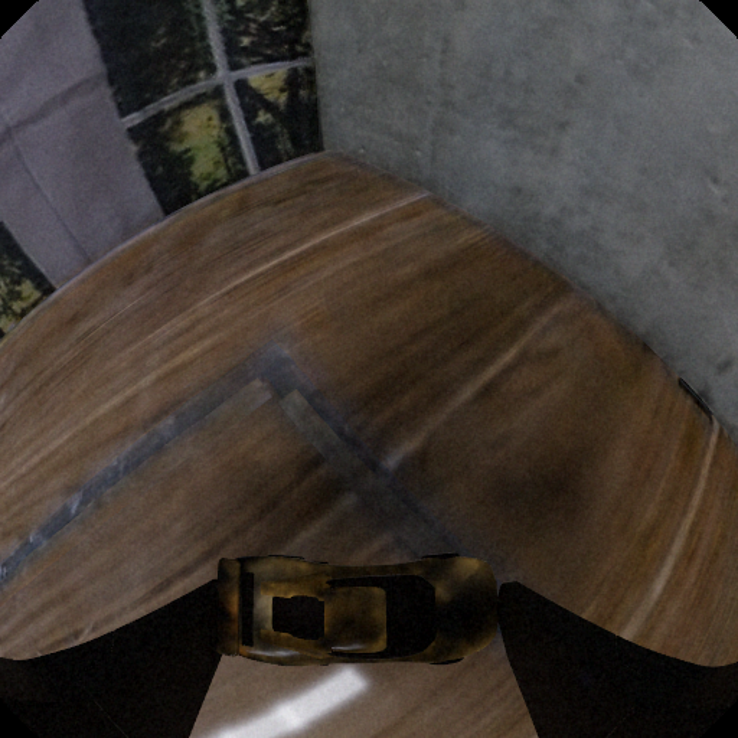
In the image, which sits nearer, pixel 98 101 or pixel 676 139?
pixel 676 139

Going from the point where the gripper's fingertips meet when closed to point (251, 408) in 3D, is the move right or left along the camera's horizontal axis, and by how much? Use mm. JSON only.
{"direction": "left", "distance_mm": 63}

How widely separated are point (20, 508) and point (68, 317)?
175 mm

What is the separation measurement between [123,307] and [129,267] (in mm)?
59

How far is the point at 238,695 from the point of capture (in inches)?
3.92

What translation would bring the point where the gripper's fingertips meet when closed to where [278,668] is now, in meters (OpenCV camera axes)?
(-0.038, 0.077, 0.039)

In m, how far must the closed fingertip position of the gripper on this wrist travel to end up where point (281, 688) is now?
0.100

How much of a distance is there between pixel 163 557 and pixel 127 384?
0.385 feet

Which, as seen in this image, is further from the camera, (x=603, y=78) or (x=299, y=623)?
(x=603, y=78)

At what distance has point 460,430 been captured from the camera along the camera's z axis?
17.7cm

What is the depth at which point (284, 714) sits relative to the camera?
0.096 meters

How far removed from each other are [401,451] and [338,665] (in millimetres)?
112

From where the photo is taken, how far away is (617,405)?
183 millimetres

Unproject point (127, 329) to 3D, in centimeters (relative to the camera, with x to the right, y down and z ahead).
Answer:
(-18.6, -3.1, 21.6)

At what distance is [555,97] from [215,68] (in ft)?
1.088

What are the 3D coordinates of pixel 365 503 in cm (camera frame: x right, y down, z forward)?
(-0.2, 6.5, 15.6)

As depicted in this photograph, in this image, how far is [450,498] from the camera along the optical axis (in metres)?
0.157

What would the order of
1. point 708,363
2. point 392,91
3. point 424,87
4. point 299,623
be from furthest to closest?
1. point 392,91
2. point 424,87
3. point 708,363
4. point 299,623

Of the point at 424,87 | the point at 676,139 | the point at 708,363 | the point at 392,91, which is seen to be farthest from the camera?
the point at 392,91

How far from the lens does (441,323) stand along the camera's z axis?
0.216 meters

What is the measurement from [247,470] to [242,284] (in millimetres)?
140

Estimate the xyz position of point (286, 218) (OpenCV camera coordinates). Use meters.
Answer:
(-0.076, -0.137, 0.284)

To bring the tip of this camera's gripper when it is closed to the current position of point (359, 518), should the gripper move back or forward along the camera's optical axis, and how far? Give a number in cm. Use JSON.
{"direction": "forward", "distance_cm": 8.1}

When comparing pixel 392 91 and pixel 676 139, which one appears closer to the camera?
pixel 676 139

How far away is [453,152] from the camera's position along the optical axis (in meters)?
0.263

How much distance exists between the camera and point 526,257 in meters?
0.258

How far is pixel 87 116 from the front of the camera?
17.3cm
